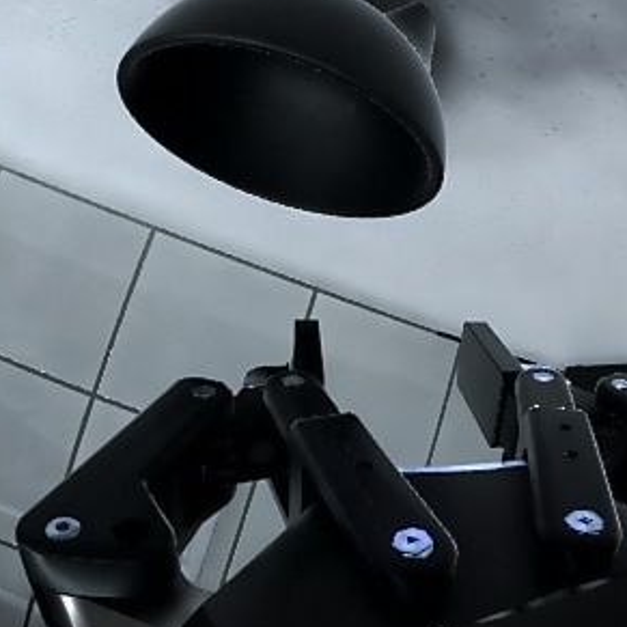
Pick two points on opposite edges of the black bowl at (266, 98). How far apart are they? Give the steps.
Real size ≈ 9.8 cm
Edges: (172, 5), (445, 165)
Size in pixels = sqrt((445 - 172)^2 + (165 - 5)^2) = 316 px
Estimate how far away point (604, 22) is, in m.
0.177
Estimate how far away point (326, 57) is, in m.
0.151
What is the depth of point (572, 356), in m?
0.645
